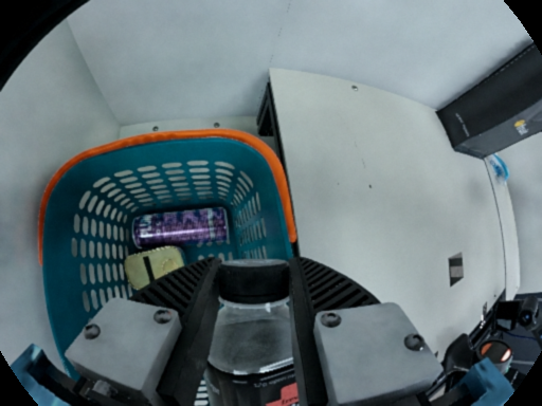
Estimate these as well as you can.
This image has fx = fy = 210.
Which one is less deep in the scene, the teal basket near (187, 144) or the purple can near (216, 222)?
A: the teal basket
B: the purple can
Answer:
A
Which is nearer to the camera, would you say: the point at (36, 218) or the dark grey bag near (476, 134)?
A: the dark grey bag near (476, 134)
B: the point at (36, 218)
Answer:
B
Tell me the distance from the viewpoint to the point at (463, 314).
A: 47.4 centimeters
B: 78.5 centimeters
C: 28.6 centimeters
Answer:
C
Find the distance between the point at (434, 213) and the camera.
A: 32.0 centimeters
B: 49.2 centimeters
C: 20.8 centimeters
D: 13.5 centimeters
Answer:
A
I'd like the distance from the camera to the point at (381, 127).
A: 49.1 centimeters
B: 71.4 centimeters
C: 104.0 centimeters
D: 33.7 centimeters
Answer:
D
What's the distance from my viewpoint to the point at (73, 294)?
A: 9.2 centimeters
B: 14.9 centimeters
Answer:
B
